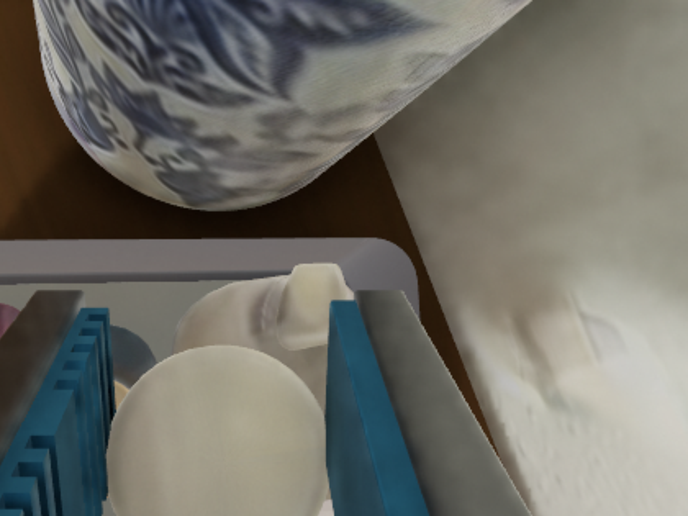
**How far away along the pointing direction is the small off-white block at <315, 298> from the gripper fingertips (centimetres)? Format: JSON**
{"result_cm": 5.8}

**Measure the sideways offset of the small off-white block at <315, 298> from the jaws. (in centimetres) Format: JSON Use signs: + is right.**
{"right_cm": 1.7}

